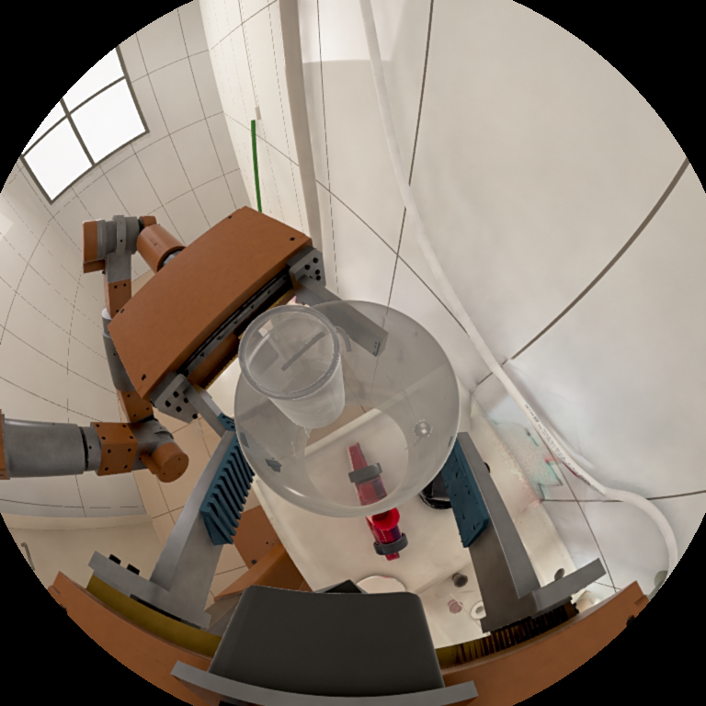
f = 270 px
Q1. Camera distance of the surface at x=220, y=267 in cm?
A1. approx. 16.6 centimeters

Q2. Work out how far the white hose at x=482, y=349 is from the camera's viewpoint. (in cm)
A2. approx. 35.2 centimeters

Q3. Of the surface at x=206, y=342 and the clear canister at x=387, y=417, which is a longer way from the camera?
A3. the surface at x=206, y=342

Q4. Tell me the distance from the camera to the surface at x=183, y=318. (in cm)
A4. approx. 14.8 centimeters

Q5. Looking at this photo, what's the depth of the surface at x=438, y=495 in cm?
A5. approx. 39.0 centimeters

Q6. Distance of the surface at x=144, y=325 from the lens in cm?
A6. approx. 14.6 centimeters

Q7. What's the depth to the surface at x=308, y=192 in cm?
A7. approx. 65.4 centimeters

